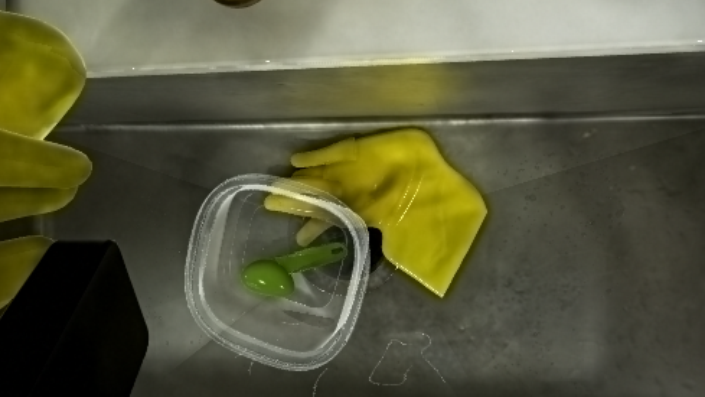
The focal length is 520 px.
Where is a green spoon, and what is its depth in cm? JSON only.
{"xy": [276, 277], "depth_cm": 51.2}
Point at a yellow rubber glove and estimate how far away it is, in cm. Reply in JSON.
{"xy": [378, 182], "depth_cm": 50.4}
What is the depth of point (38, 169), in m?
0.17
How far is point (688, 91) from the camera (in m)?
0.37
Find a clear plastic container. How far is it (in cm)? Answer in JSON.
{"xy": [261, 322], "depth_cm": 52.3}
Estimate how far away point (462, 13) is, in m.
0.27
